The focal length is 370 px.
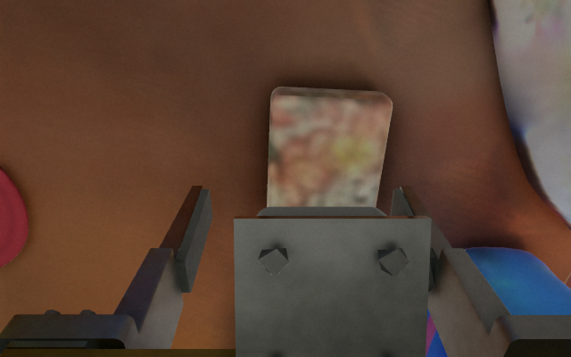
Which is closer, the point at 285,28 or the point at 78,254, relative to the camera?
the point at 285,28

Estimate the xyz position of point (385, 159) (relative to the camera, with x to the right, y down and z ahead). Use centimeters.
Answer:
(5.4, -1.0, 19.8)

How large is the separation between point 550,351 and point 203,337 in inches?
8.49

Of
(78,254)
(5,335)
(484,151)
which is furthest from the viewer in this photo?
(78,254)

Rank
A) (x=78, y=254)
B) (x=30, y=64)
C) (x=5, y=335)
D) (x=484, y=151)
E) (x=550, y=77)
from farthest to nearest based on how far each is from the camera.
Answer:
(x=78, y=254)
(x=484, y=151)
(x=30, y=64)
(x=550, y=77)
(x=5, y=335)

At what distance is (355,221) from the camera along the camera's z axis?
50mm

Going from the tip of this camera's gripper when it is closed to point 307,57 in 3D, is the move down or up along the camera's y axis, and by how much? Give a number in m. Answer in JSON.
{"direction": "up", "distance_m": 0.067}

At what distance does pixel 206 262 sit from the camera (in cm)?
22.3

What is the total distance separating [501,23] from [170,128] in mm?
162

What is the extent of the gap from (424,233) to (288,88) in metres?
0.131

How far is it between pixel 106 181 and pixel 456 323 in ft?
0.585

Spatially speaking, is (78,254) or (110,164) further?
(78,254)

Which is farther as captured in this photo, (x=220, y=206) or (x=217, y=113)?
(x=220, y=206)

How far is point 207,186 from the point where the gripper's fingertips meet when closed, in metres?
0.070

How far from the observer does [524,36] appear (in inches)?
6.06

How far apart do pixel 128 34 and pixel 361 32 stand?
10.7 centimetres

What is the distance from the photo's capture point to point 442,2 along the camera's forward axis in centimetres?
16.7

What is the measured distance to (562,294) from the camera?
0.178m

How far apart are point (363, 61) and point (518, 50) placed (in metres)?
0.066

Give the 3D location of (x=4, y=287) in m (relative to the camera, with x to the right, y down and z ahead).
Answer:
(-0.174, 0.067, 0.228)

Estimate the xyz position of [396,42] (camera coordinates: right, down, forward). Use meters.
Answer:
(0.052, -0.064, 0.173)

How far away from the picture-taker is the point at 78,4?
0.164 metres

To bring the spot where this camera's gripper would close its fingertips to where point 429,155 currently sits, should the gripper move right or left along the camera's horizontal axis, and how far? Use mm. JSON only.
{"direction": "right", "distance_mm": 71}

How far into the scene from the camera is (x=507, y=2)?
15.5cm

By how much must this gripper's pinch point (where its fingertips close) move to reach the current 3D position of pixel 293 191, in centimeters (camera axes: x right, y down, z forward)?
(-0.3, -0.4, 3.0)

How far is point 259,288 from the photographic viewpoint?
5.1 cm

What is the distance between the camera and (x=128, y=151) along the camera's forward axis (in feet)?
0.633
